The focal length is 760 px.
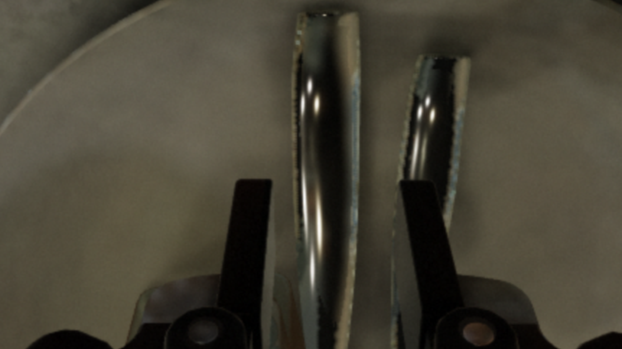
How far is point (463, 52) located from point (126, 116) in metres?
0.084

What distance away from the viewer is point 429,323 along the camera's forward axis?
0.121 metres

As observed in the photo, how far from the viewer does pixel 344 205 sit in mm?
190

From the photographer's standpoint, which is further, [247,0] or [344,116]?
[344,116]

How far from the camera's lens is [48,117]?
0.172m

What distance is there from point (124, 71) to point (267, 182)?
49 millimetres

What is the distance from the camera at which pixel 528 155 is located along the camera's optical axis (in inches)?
7.84

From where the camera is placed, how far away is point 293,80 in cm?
17.8

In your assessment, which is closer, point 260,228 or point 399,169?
point 260,228

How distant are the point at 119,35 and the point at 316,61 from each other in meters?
0.045

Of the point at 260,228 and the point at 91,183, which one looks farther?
the point at 91,183

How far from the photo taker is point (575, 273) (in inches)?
8.73

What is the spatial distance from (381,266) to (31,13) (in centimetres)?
11.6

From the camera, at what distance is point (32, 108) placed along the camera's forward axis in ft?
0.542

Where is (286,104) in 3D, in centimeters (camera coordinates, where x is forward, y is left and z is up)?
(18.9, 0.6, 1.8)

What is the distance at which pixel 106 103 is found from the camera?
17.9 cm

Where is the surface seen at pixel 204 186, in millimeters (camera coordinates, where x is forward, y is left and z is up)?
(203, 29, -3)
